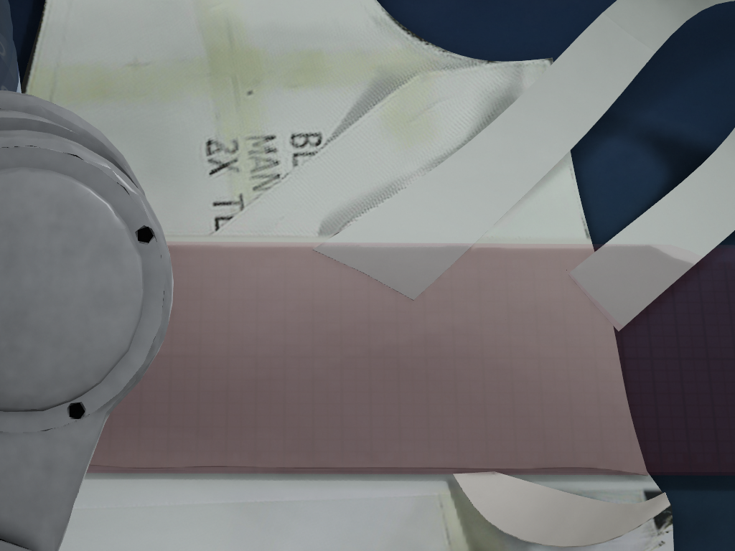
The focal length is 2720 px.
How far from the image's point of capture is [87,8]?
42.15 inches

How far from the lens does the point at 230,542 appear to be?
92.5 cm

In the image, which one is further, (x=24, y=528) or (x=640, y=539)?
(x=640, y=539)

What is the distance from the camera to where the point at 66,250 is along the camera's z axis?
0.572 metres

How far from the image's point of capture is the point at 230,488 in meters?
0.938

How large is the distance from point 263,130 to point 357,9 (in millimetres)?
73

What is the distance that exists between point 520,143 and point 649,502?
0.184 m

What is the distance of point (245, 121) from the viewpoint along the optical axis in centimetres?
103.7

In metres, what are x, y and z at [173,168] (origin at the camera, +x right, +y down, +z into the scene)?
(-0.073, -0.040, 1.022)

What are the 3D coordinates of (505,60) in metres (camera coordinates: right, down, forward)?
(0.054, -0.084, 1.068)

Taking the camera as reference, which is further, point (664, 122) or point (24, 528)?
point (664, 122)

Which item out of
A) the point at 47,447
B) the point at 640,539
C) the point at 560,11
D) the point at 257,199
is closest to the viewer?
the point at 47,447

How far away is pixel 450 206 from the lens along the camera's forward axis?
3.322 ft

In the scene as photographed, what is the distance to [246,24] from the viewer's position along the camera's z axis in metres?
1.068

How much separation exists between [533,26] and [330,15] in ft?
0.265

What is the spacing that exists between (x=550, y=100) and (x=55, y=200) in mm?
476

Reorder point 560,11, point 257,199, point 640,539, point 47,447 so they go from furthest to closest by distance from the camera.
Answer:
point 560,11 > point 257,199 > point 640,539 > point 47,447

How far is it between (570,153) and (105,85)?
18.0 cm

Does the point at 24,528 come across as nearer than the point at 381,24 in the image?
Yes

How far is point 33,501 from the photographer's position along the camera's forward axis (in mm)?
581

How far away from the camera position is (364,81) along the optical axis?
3.450ft

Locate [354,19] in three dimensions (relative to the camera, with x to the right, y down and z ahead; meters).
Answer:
(-0.005, -0.101, 1.071)

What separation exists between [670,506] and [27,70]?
1.000 ft
